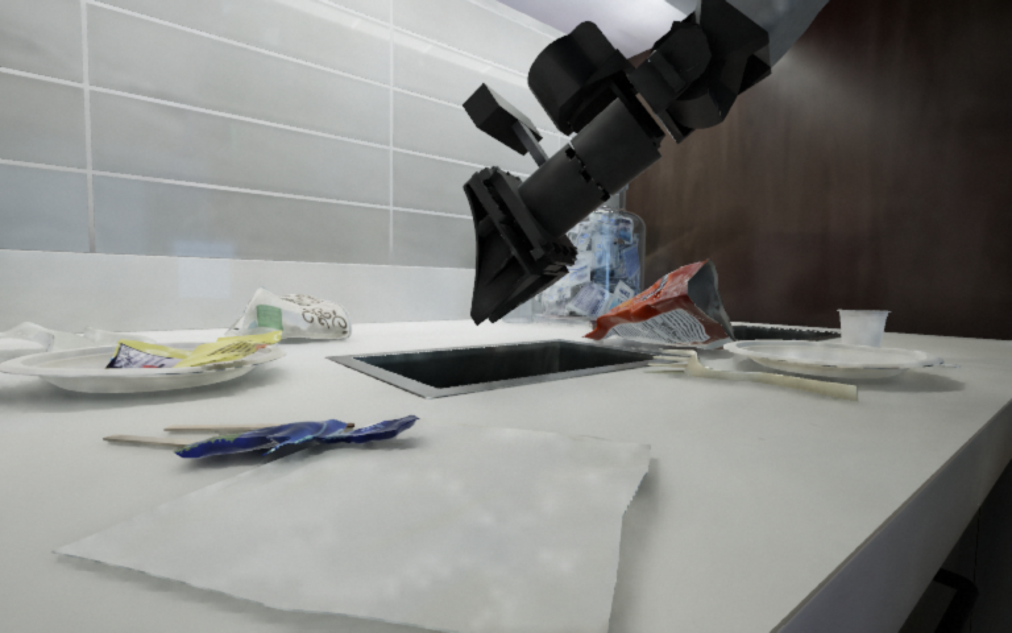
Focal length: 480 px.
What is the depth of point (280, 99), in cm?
72.1
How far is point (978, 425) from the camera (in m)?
0.24
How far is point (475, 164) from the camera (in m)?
0.94
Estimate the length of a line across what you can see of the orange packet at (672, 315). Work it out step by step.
True span: about 14.9 cm
Edges: (593, 339), (722, 301)
Apparent span = sqrt((722 - 593)^2 + (339 - 301)^2) = 134 px
